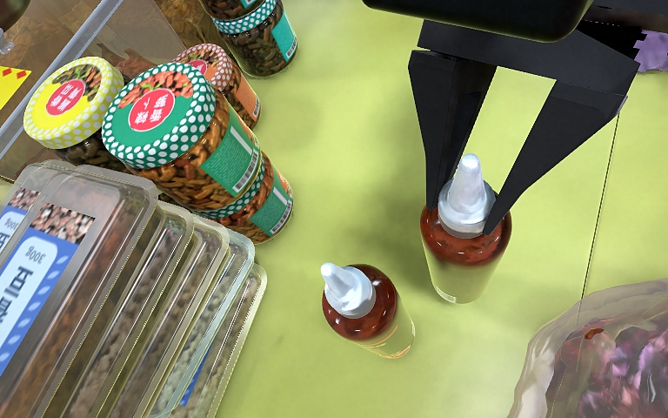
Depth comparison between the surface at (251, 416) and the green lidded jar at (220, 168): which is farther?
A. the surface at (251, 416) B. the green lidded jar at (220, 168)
A. the surface at (251, 416)
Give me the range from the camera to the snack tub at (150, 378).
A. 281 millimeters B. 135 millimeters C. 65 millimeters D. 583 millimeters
A. 281 millimeters
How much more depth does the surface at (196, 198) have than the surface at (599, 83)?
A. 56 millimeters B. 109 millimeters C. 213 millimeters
C. 213 millimeters
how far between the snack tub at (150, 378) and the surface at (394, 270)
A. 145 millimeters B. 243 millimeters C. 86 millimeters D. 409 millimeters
B. 243 millimeters
